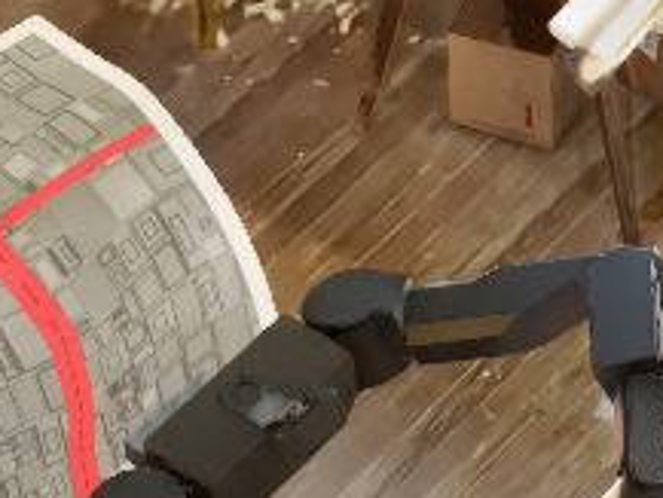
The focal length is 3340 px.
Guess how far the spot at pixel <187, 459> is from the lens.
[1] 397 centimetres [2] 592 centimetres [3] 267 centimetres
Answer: [1] 397 centimetres
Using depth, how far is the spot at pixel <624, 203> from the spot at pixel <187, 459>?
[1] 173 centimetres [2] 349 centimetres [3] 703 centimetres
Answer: [1] 173 centimetres
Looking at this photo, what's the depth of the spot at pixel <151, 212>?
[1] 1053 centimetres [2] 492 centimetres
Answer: [2] 492 centimetres
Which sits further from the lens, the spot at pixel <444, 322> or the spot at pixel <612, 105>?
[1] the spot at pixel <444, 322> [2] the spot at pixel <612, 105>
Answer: [2] the spot at pixel <612, 105>
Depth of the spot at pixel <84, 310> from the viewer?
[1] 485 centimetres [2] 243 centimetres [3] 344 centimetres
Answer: [1] 485 centimetres
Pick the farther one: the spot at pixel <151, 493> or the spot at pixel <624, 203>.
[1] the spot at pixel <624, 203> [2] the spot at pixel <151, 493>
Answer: [1] the spot at pixel <624, 203>
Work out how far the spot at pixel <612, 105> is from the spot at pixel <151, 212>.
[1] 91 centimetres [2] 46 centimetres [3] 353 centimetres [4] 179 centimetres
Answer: [1] 91 centimetres
